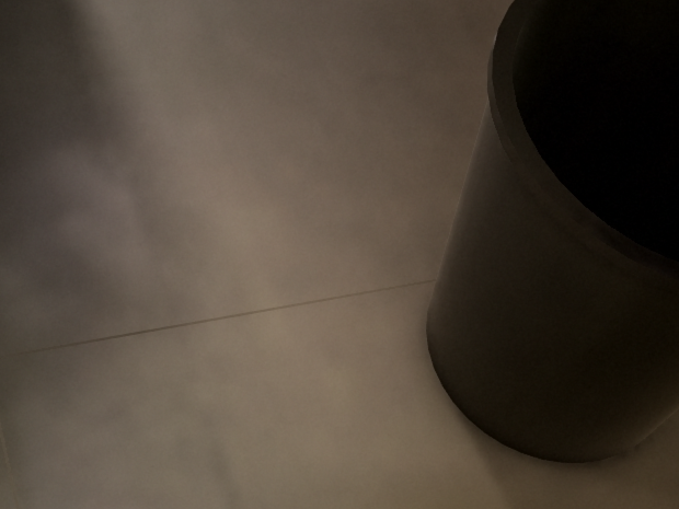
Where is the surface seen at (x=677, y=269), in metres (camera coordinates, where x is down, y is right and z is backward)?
(0.008, 0.180, -0.793)

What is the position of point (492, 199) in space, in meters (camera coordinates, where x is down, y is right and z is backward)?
(-0.032, 0.090, -0.878)

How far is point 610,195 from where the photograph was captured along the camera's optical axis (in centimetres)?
109.0

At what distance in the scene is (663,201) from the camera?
42.10 inches

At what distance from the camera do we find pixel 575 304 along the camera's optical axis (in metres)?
0.861

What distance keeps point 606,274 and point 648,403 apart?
6.18 inches

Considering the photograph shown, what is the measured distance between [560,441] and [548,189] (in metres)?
0.259

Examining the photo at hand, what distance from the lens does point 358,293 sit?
3.545 feet

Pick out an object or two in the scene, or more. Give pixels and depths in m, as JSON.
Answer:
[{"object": "black bin", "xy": [559, 268], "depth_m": 0.846}]

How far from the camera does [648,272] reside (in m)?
0.792

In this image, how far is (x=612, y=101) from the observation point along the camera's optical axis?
3.341 ft

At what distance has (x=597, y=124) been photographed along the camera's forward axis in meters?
1.036

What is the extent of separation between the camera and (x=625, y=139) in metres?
1.045

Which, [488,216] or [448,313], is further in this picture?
[448,313]

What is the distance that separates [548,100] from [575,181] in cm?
10.2

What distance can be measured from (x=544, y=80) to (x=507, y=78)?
0.141 metres

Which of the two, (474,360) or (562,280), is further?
(474,360)

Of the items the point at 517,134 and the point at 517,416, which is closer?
the point at 517,134
